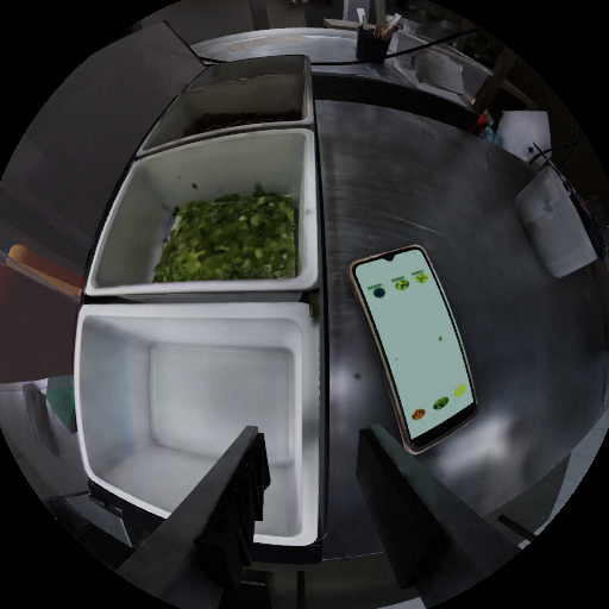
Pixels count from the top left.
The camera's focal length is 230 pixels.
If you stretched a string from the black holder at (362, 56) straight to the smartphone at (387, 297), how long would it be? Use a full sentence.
The distance from the black holder at (362, 56) to the smartphone at (387, 297) is 64.8 cm.
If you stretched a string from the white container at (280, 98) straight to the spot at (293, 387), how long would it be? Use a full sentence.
The distance from the white container at (280, 98) to the spot at (293, 387) is 25.9 cm.
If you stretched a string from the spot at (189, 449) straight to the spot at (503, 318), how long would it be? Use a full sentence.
The distance from the spot at (189, 449) to the spot at (503, 318) is 30.7 cm.
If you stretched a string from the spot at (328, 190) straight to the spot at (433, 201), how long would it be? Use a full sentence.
The distance from the spot at (328, 190) to the spot at (433, 201) is 11.7 cm.
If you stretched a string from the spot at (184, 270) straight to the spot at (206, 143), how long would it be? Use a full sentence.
The distance from the spot at (184, 270) to the spot at (206, 143) is 8.6 cm.
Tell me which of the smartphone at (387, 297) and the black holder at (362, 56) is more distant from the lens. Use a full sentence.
In terms of distance to the camera, between the smartphone at (387, 297) and the black holder at (362, 56) the larger belongs to the black holder.
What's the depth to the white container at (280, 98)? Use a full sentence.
The white container at (280, 98) lies at roughly 15.8 cm from the camera.
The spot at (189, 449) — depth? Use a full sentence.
In camera coordinates, the spot at (189, 449) has a depth of 12.5 cm.
